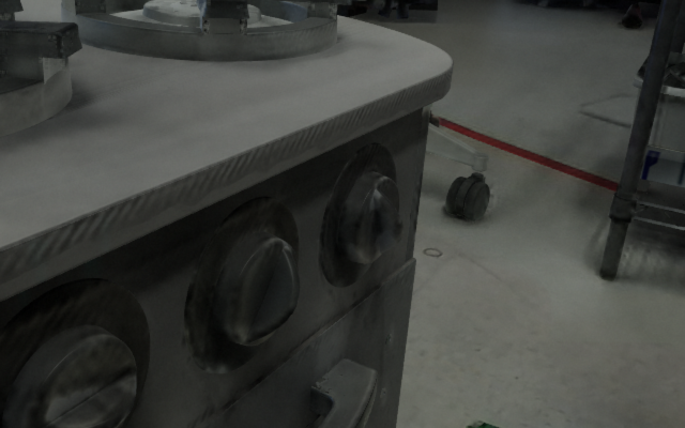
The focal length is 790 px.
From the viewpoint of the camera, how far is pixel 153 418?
0.24 m

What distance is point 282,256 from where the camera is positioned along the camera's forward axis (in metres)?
0.26

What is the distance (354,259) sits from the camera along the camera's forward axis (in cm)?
31.3

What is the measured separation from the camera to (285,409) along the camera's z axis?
304 mm

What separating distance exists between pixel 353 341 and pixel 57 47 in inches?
6.87

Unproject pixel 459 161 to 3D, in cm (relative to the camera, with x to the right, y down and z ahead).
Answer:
(19.8, -9.0, 134.1)

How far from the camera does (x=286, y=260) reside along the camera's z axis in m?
0.26

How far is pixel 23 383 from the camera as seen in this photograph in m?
0.18

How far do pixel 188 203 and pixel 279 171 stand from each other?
0.04 metres

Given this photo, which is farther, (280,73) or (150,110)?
(280,73)

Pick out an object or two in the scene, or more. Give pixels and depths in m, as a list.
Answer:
- office chair (469,205): 1.305 m
- stove knob (246,287): 0.245 m

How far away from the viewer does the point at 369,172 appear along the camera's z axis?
31.4cm

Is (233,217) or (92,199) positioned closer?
(92,199)

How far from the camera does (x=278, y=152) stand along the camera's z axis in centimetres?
24.5

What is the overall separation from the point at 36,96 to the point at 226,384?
11.0cm

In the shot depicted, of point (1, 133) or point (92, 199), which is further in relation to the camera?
point (1, 133)

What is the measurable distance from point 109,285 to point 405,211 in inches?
7.15

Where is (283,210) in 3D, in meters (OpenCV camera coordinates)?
(-0.020, -0.001, 0.266)
